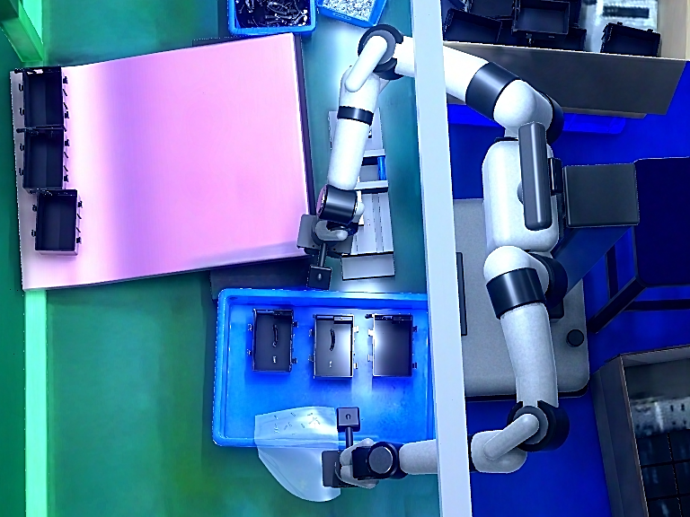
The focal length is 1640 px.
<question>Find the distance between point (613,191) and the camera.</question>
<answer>2.88 m</answer>
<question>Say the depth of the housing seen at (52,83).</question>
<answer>3.33 m</answer>
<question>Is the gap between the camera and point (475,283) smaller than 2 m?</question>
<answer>nope</answer>
